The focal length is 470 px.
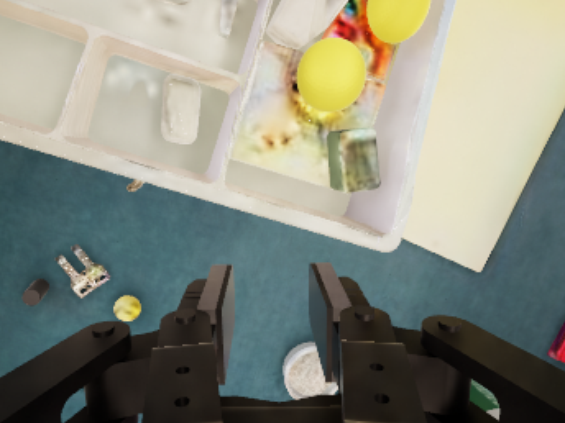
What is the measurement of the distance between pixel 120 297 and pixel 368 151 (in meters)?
0.301

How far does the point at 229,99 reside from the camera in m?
0.239

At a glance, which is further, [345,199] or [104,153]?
[345,199]

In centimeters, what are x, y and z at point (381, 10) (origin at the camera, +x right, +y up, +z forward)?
(4.4, 8.9, 21.0)

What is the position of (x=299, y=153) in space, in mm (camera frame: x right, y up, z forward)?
(8, 29, 232)

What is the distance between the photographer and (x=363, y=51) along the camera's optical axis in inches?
9.24

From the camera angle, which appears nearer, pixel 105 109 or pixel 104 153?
pixel 104 153

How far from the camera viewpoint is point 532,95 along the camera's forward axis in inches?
18.95

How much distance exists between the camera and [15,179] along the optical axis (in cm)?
39.0

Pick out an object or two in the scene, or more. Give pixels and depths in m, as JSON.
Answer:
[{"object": "yellow ball", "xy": [345, 76], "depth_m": 0.203}, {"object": "small silver keys", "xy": [91, 268], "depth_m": 0.413}, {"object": "small rectangular block", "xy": [344, 146], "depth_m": 0.218}]

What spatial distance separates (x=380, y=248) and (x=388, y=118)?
75mm

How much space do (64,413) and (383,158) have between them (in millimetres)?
393

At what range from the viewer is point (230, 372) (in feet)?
1.528

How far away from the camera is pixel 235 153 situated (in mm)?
224

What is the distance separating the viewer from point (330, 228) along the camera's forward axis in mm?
202

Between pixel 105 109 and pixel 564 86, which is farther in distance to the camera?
pixel 564 86

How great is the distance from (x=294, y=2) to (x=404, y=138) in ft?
0.264

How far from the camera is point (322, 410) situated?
0.081m
